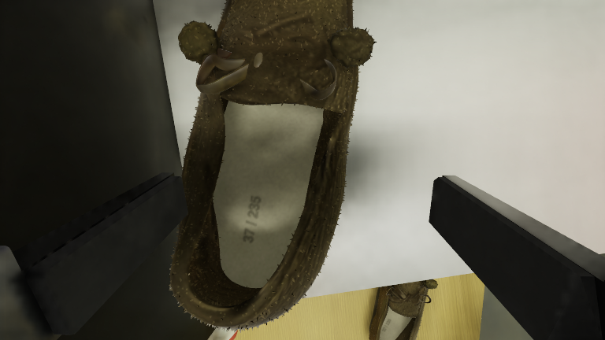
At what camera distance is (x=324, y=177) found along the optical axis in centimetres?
10.3

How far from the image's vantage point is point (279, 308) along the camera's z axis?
4.23 inches

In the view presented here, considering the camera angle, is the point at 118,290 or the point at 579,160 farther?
the point at 579,160

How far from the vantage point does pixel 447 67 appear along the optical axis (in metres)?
0.170

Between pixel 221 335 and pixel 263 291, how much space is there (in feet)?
1.277

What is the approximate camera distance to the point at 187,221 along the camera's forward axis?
109 millimetres

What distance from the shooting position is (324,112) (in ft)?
0.525

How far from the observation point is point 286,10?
0.117 m

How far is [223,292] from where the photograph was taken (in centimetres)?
14.0

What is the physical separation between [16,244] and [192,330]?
12.0 cm

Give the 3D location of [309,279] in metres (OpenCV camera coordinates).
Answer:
(0.004, 0.056, 0.118)

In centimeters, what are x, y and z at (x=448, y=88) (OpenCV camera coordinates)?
(10.6, -5.9, 16.9)

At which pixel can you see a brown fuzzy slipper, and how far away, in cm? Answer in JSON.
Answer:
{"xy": [262, 226], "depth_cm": 15.2}

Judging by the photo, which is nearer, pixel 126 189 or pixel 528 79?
pixel 126 189

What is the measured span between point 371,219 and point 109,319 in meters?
0.159

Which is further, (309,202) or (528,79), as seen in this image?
(528,79)

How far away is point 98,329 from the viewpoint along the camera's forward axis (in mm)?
105

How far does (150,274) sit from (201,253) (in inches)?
1.56
